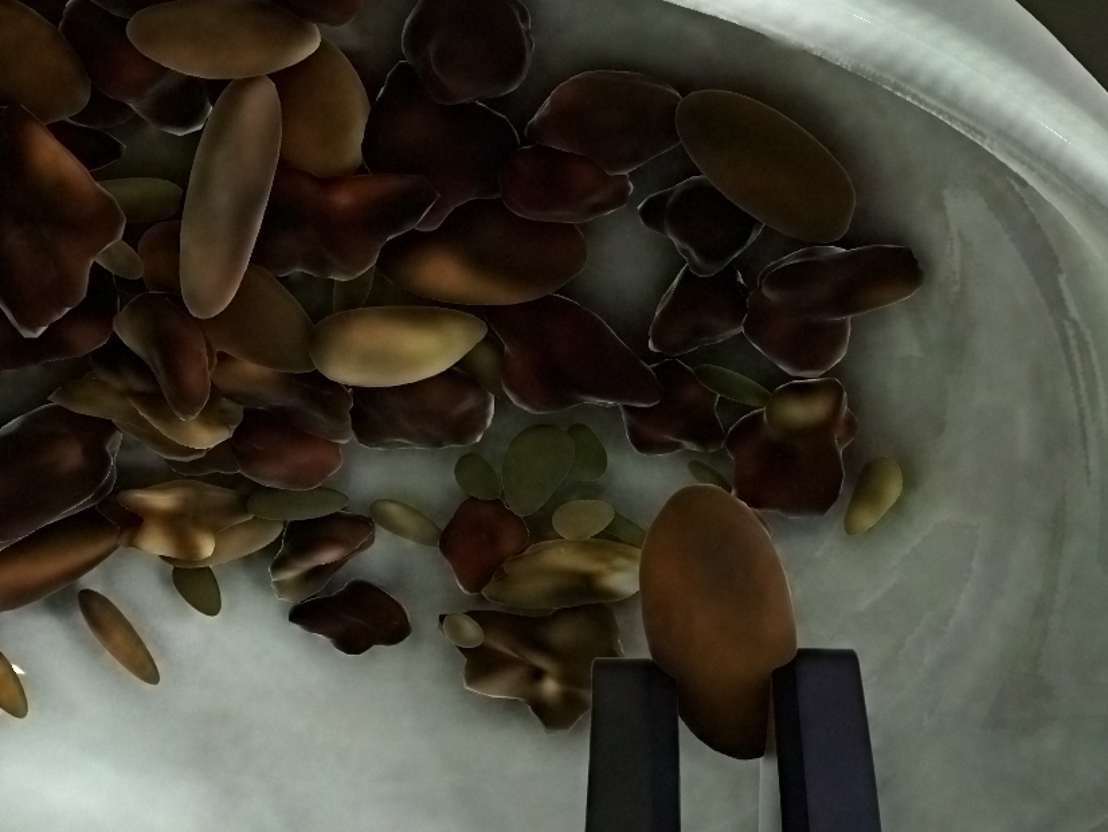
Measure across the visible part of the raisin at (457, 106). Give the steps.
Actual size ≈ 1.3 cm
Endpoints: (386, 77), (514, 129)
Size in the image = √((514 - 386)² + (129 - 77)²) = 138 px
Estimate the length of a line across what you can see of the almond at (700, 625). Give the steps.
Actual size ≈ 1.1 cm
Endpoints: (646, 634), (793, 610)
Size in the image = √((793 - 646)² + (634 - 610)²) = 149 px
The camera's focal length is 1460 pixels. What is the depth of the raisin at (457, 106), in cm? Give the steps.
Distance from the camera = focal length · actual size / size in the image = 1460 · 1.3 / 138 = 13.8 cm
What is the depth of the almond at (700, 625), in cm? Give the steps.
Distance from the camera = focal length · actual size / size in the image = 1460 · 1.1 / 149 = 10.8 cm
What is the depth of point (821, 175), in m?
0.132
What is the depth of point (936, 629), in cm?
17.1
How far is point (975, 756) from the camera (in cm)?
16.6
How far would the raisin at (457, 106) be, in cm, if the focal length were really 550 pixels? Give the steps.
Distance from the camera = focal length · actual size / size in the image = 550 · 1.3 / 138 = 5.2 cm
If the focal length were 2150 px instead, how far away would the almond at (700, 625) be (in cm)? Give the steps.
Distance from the camera = focal length · actual size / size in the image = 2150 · 1.1 / 149 = 15.9 cm
